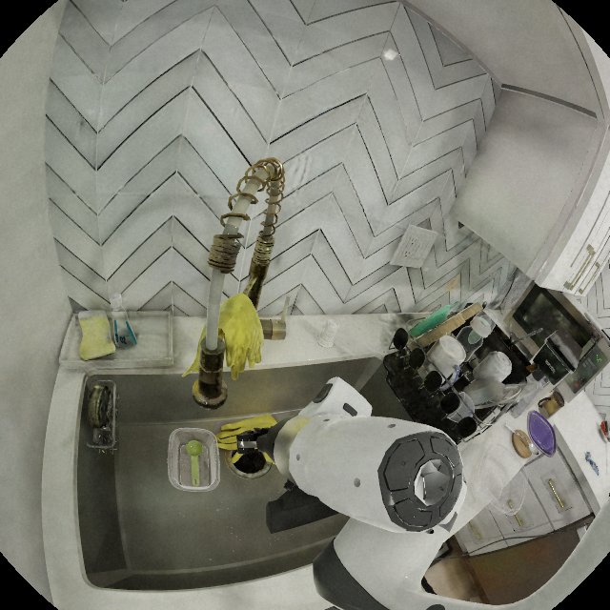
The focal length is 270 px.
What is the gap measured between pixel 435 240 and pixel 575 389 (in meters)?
0.943

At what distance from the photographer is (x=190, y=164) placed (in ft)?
1.261

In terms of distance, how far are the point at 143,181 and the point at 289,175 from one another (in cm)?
26.4

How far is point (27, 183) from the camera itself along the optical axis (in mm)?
225

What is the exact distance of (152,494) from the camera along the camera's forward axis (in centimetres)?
44.4

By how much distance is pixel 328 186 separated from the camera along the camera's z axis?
49.8cm

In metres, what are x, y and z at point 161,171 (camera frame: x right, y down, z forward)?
(-0.242, -0.226, 0.372)

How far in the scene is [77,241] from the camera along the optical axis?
381 mm

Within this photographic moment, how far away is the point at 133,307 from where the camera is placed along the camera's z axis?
527 mm

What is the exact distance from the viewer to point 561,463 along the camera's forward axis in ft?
1.857

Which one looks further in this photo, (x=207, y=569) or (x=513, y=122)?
(x=513, y=122)

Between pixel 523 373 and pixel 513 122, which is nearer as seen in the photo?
pixel 513 122

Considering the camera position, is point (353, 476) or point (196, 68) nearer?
point (353, 476)

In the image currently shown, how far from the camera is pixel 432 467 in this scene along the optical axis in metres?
0.133

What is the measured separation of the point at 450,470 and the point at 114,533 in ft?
2.051

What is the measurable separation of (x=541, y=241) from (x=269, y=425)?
803mm

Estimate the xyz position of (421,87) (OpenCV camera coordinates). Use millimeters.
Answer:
(237, -443, 387)
